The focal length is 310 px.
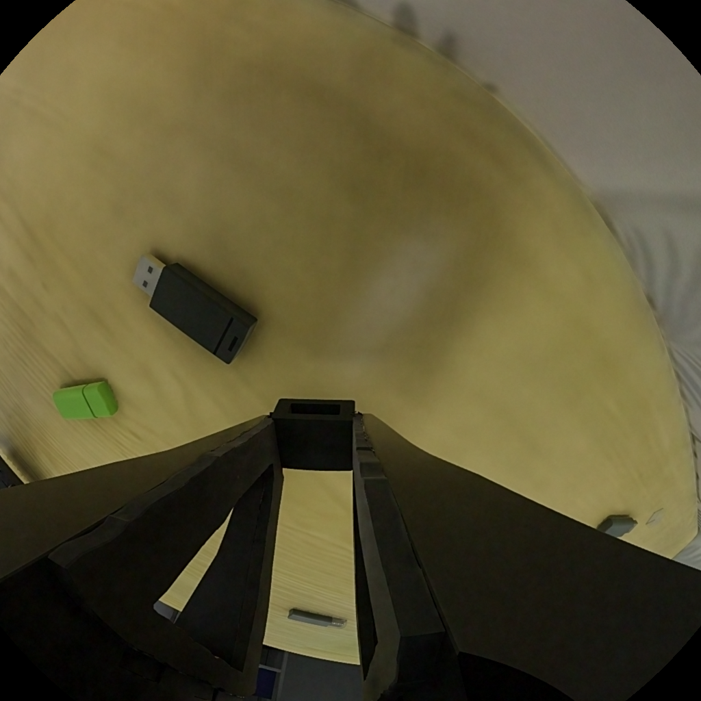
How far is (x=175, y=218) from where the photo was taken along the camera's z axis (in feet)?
0.29

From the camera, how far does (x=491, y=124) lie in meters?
0.07

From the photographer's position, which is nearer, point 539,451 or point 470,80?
point 470,80

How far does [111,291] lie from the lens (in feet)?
0.33

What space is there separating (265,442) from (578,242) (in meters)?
0.12

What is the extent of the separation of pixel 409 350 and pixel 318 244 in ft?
0.15

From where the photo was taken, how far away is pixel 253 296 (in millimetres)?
99

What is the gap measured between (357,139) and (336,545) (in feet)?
0.63

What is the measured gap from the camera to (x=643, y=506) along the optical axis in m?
0.14

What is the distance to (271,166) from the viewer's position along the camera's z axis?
8.2 centimetres

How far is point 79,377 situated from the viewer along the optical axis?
12.1 cm

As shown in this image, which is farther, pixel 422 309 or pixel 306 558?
pixel 306 558

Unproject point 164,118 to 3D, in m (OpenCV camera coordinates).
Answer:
(-0.067, -0.084, 0.074)

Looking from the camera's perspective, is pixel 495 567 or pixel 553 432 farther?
pixel 553 432

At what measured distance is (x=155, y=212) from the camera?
0.290ft

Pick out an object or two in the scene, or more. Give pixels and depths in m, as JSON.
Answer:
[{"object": "black usb drive cap", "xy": [326, 441], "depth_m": 0.070}, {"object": "green usb drive cap", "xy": [97, 398], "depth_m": 0.114}]

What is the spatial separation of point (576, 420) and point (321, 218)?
0.14 metres

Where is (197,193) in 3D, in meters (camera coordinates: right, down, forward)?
(-0.052, -0.053, 0.086)
